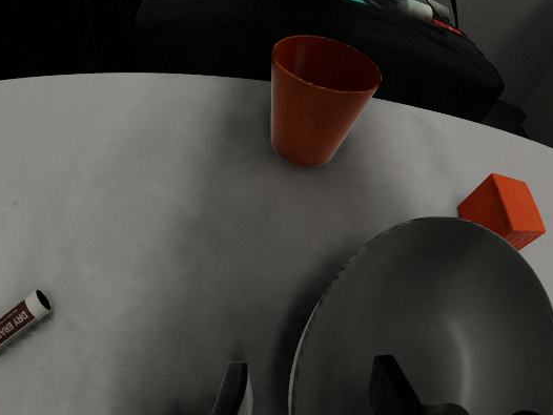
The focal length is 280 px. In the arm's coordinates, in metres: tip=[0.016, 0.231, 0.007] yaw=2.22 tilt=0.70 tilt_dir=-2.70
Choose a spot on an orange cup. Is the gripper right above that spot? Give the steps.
Orange cup: at (302, 67)
Spot straight below the gripper: (297, 374)
Offset right in the image ≈ 0.004 m
Offset up in the image ≈ 0.213 m
Image right, in the arm's axes = (cos(yaw), sin(yaw)) = (cos(2.22), sin(2.22)) = (-0.605, 0.797)
Image up, in the arm's axes = (-sin(yaw), cos(yaw)) = (-0.797, -0.605)
Move = offset right * image right + offset up * image up = 0.004 * (-0.605, 0.797) + 0.213 * (-0.797, -0.605) = (-0.172, -0.126) m
New position = tip + move = (0.016, 0.231) + (-0.172, -0.126) = (-0.156, 0.105) m
Distance to move = sqrt((-0.172)^2 + (-0.126)^2) = 0.213 m
Lined up (within 0.02 m)? 0.213 >= 0.02, so no
